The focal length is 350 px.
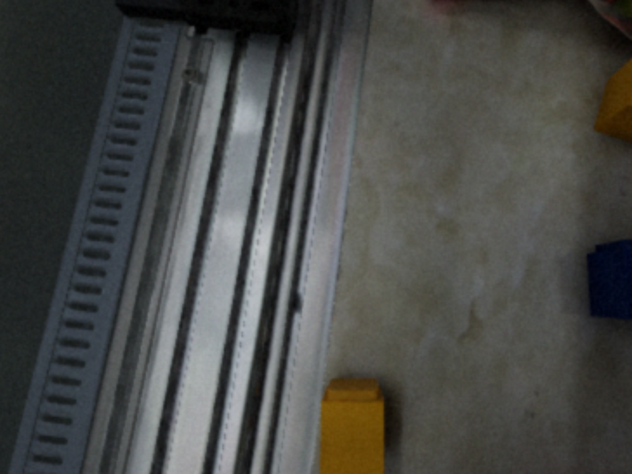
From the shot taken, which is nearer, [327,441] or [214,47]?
[327,441]

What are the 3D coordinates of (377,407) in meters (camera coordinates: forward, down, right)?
(0.172, 0.086, 0.033)

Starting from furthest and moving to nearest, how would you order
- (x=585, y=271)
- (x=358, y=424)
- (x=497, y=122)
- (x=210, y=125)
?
(x=210, y=125) > (x=497, y=122) > (x=585, y=271) > (x=358, y=424)

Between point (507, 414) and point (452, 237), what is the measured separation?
0.109m

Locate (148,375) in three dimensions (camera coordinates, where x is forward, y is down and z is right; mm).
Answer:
(225, 84, -97)

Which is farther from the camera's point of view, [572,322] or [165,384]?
[165,384]

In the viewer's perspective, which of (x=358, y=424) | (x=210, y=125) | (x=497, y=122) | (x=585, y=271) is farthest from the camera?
(x=210, y=125)

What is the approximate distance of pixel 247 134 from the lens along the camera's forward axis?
0.795ft

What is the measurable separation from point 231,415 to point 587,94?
306 millimetres

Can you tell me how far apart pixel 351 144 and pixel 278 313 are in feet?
0.416

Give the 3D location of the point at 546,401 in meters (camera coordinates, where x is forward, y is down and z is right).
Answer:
(0.187, 0.098, 0.137)

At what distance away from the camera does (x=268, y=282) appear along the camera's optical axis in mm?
226

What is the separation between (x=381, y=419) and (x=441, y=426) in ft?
0.166

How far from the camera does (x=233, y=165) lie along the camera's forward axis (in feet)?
0.787

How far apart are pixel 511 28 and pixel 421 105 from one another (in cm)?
8.6

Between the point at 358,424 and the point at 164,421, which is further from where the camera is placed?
the point at 164,421

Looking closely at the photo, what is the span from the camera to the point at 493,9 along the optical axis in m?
0.231

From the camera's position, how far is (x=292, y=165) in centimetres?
25.5

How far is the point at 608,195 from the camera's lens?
20.0 centimetres

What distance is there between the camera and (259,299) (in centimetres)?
22.3

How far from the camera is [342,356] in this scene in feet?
0.684

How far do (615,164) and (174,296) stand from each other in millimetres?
294

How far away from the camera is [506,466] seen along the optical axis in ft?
0.608
